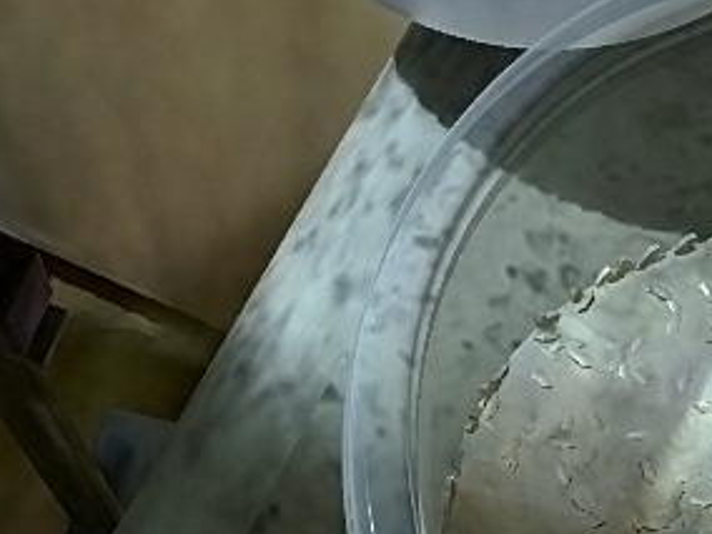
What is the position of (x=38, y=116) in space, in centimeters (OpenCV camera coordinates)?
(-20.0, -9.5, 88.7)

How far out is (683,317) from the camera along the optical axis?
0.222 meters

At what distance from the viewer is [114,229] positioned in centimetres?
98.8

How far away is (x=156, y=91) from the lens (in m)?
0.786

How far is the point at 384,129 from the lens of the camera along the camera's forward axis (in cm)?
25.7

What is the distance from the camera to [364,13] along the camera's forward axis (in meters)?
0.633

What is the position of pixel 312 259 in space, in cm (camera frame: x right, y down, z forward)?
(-0.8, -0.1, 24.5)

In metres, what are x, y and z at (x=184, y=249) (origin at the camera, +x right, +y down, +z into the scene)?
(-0.117, -0.012, 0.960)

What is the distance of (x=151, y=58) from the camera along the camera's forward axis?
75.8 centimetres

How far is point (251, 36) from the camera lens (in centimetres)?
69.2

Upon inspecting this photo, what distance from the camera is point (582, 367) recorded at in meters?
0.219

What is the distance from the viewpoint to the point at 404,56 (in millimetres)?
268
